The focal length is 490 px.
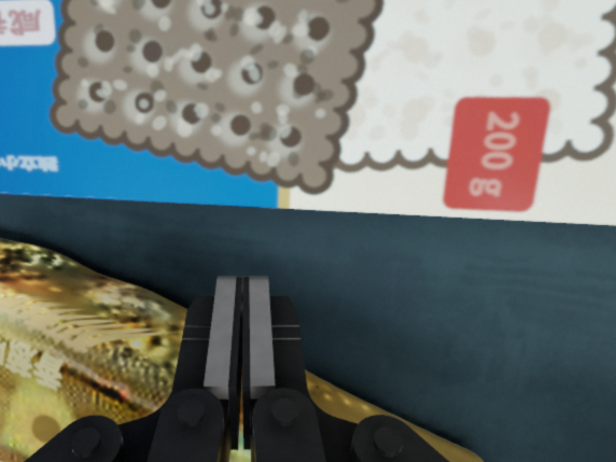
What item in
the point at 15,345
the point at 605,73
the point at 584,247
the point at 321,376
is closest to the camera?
the point at 605,73

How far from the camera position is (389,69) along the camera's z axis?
0.341 ft

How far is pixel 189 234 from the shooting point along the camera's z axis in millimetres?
171

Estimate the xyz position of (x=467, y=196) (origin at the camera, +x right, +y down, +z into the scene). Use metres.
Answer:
(0.034, -0.008, 0.110)

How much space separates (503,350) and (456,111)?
0.099 metres

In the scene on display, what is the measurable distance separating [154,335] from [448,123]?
10.6 cm

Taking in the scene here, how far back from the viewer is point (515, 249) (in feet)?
0.534

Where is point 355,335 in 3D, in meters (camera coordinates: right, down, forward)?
(0.016, 0.037, 0.176)

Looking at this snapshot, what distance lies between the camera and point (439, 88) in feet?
0.342

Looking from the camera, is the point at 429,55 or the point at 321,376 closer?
the point at 429,55

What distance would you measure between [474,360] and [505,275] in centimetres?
3.2

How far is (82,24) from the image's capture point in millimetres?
106

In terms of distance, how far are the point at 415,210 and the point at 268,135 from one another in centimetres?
3.7

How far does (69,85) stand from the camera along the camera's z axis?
0.111 metres

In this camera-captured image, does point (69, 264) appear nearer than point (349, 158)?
No

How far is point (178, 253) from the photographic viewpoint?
17.4 cm

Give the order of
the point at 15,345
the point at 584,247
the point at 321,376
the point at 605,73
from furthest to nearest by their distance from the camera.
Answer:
the point at 321,376 → the point at 584,247 → the point at 15,345 → the point at 605,73

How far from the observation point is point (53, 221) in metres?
0.175

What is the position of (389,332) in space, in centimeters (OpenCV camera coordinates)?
(2.7, 3.5, 17.5)

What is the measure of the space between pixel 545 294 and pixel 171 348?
0.120m

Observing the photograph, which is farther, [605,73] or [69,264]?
[69,264]

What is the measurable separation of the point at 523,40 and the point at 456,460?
0.424 ft

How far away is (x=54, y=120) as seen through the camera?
4.46 inches
